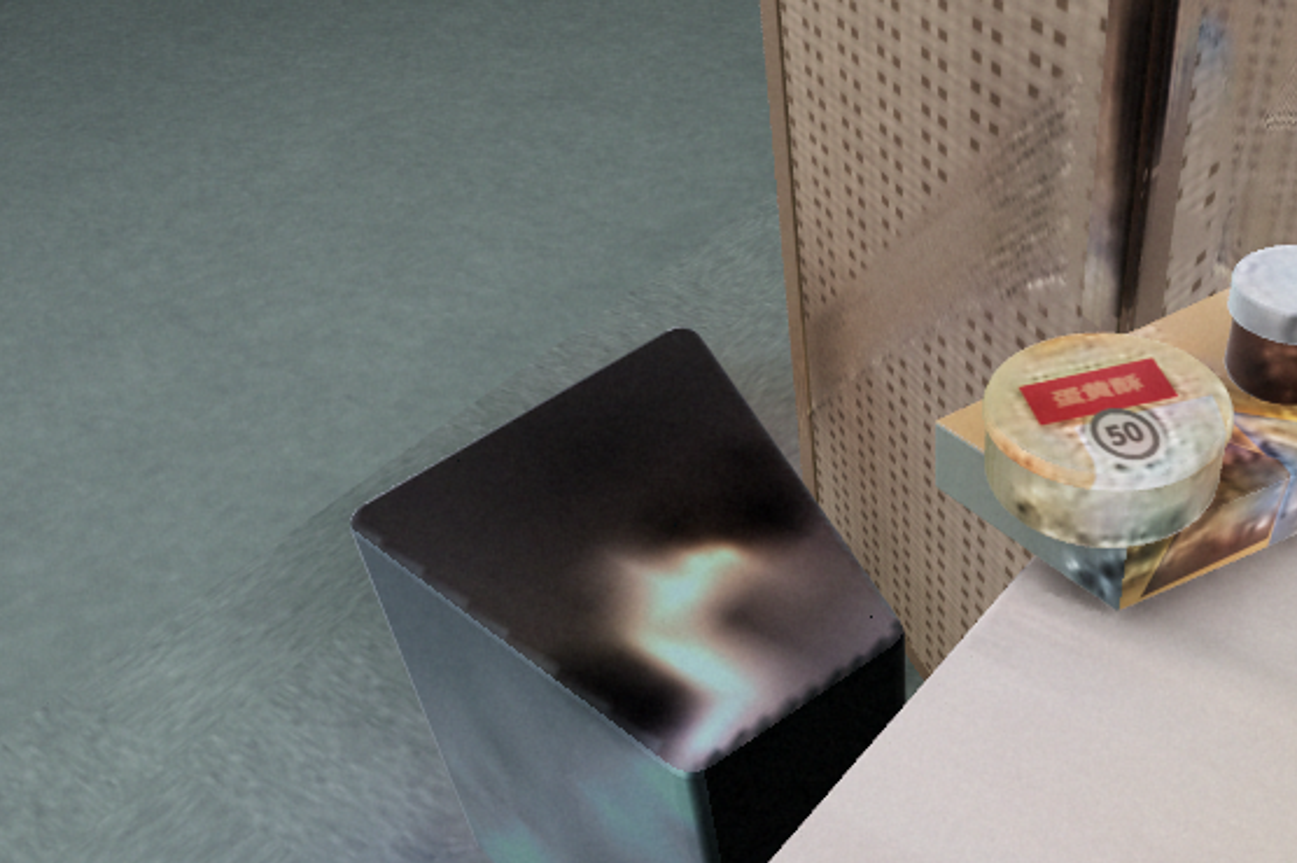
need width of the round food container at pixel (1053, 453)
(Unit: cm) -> It measures about 6.5 cm.
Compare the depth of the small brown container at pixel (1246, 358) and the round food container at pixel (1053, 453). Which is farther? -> It's the small brown container.
